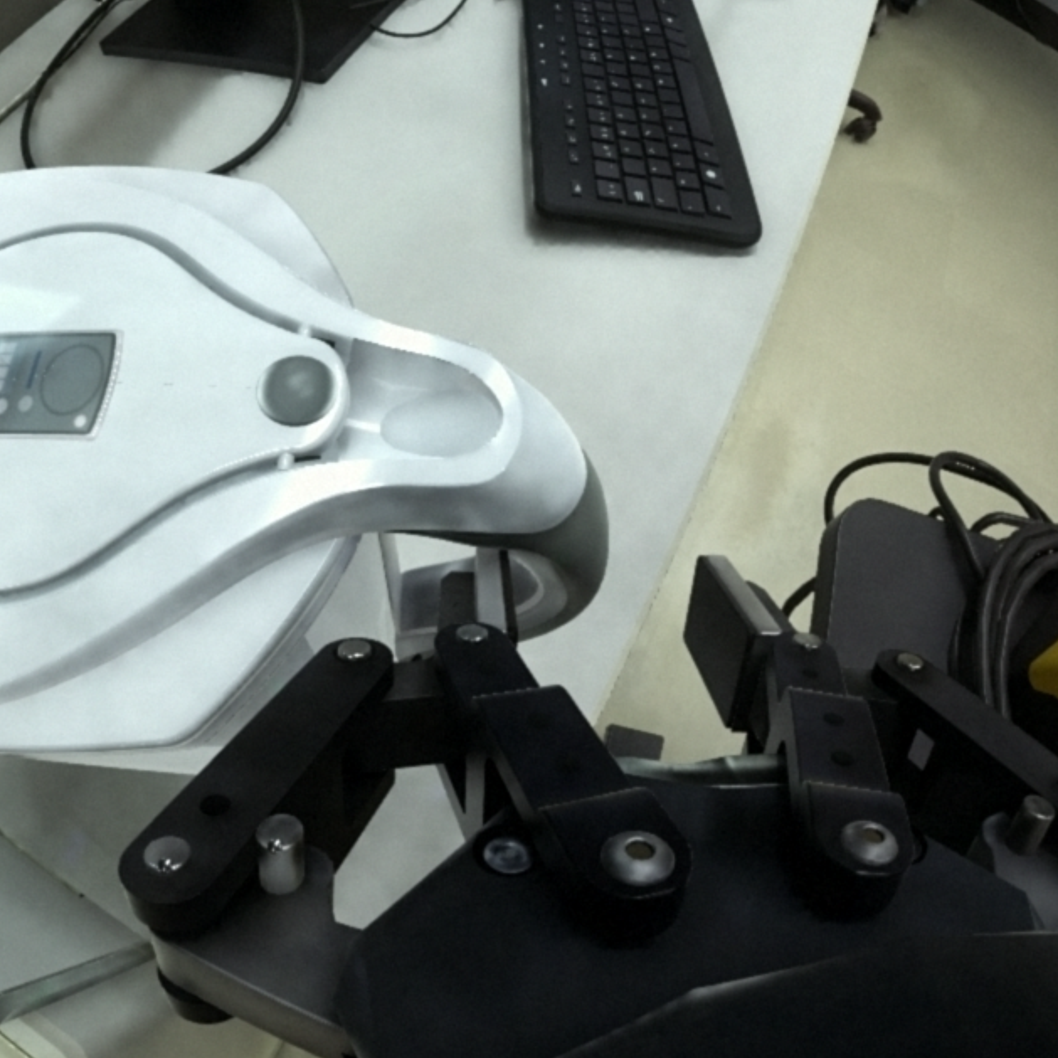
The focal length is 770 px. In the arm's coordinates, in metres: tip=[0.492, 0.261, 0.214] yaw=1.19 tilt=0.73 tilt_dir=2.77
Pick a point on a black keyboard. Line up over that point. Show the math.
Black keyboard: pixel (597, 105)
Going straight down, the gripper lands at: (524, 708)
Gap right in the image ≈ 0.048 m
Gap up in the image ≈ 0.403 m
Image right, in the arm's axes = (cos(yaw), sin(yaw)) = (cos(1.19), sin(1.19)) = (0.372, 0.928)
Image up, in the arm's axes = (-sin(yaw), cos(yaw)) = (-0.928, 0.372)
Move = gap right × image right + gap up × image up = 0.048 × (0.372, 0.928) + 0.403 × (-0.928, 0.372) = (-0.356, 0.194) m
Goal = tip + move = (0.492, 0.261) + (-0.356, 0.194) = (0.136, 0.455) m
Distance to move = √((-0.356)² + 0.194²) = 0.405 m
Lined up already (within 0.02 m)? 0.405 ≥ 0.02, so no
